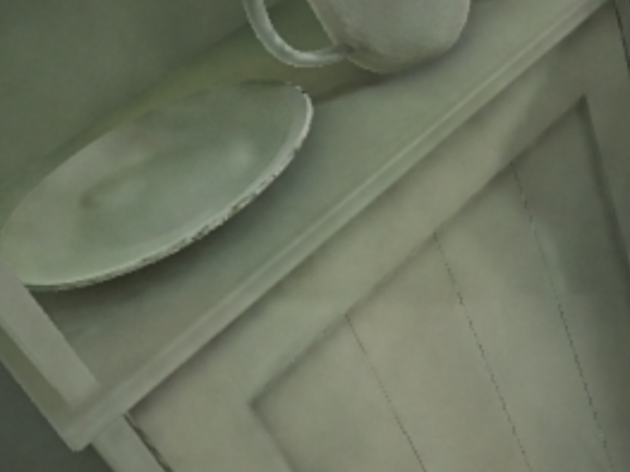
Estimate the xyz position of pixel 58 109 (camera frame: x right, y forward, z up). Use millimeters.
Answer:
(-181, 556, 90)

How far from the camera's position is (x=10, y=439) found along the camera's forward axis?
2.076 ft

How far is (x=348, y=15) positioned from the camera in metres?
0.402

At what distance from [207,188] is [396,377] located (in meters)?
0.137

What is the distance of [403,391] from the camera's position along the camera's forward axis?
41.7 centimetres

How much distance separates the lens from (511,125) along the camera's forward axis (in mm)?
413

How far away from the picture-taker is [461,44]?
42.7 centimetres

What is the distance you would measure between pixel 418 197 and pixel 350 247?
0.045 m

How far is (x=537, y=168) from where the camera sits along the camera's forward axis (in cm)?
44.2

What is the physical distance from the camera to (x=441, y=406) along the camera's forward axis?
0.438 metres

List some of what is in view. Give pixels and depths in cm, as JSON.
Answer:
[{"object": "white plate", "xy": [104, 224], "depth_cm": 41.6}]

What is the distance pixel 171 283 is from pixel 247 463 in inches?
3.45

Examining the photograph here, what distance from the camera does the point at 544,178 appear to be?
448mm

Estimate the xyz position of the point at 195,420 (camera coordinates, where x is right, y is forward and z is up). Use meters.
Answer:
(-0.050, 0.336, -0.077)

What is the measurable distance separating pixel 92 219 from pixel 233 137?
0.088 metres
